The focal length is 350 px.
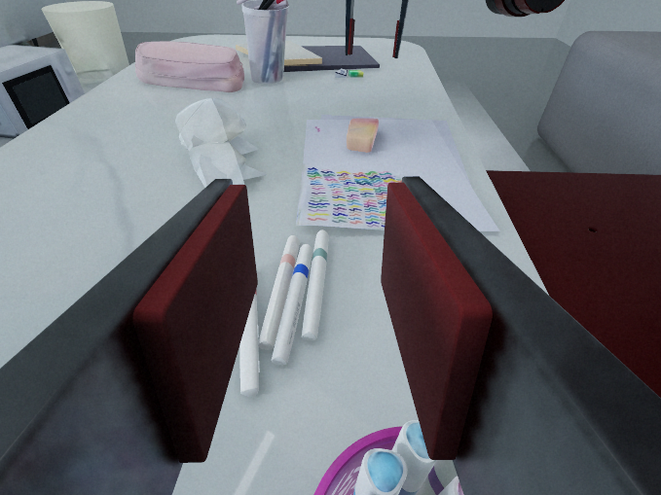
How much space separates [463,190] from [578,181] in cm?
35.0

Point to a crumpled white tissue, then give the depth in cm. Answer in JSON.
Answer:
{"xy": [204, 126], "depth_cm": 45.4}

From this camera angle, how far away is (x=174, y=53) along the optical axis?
0.709 meters

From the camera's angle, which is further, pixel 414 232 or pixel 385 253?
pixel 385 253

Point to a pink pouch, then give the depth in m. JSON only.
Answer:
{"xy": [207, 62], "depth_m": 0.670}

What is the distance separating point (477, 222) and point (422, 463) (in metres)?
0.330

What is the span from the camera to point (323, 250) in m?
0.342

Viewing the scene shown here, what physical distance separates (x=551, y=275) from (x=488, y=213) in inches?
5.88

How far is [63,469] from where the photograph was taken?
0.078 feet

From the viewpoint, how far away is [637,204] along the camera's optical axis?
1.954 feet

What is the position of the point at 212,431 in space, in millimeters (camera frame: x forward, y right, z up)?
(46, -16, -24)

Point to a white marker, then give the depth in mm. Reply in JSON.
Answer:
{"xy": [276, 299], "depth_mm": 295}

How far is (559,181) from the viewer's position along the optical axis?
64.7cm

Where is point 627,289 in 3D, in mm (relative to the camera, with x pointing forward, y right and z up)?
(455, 375, -53)

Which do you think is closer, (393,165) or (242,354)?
(242,354)

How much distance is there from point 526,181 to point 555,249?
0.185 meters

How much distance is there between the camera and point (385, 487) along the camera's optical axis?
0.098 meters

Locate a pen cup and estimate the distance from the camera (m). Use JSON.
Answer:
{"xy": [267, 28], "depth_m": 0.660}

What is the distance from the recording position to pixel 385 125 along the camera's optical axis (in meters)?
0.584

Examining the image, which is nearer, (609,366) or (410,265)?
(609,366)

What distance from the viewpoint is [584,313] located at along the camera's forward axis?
1.394 ft
